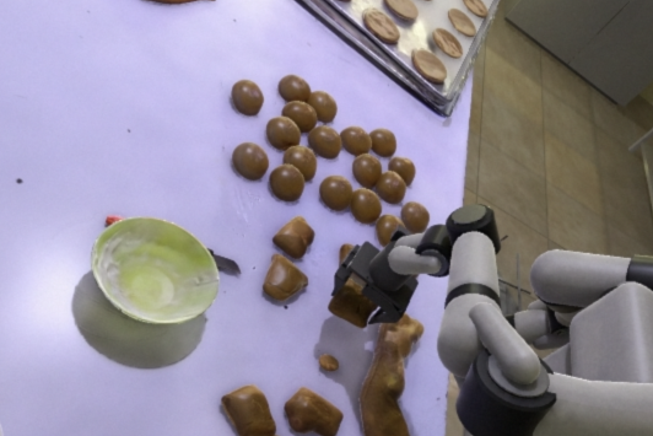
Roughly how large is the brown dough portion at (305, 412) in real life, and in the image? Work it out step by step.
True span ~ 8.3 cm
Edge pixels: (287, 401), (337, 431)
Apparent span = sqrt((337 - 287)**2 + (431 - 401)**2) = 58 px
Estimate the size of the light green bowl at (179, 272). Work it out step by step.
True span ~ 15.8 cm
Edge pixels: (110, 226), (199, 315)
Apparent span = sqrt((199 - 110)**2 + (315 - 226)**2) = 126 px
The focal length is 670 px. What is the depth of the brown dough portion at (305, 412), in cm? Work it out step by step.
Depth = focal length * true span / apparent span = 670 * 8.3 / 58 = 95.9 cm
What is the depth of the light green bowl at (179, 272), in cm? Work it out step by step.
Depth = focal length * true span / apparent span = 670 * 15.8 / 126 = 84.0 cm
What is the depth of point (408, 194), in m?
1.341
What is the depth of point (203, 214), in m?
1.019
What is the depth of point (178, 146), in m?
1.057
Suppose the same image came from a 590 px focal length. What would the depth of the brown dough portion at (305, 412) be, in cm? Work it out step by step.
Depth = focal length * true span / apparent span = 590 * 8.3 / 58 = 84.4 cm
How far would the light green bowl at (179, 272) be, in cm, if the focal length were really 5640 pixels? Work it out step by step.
Depth = focal length * true span / apparent span = 5640 * 15.8 / 126 = 707.2 cm
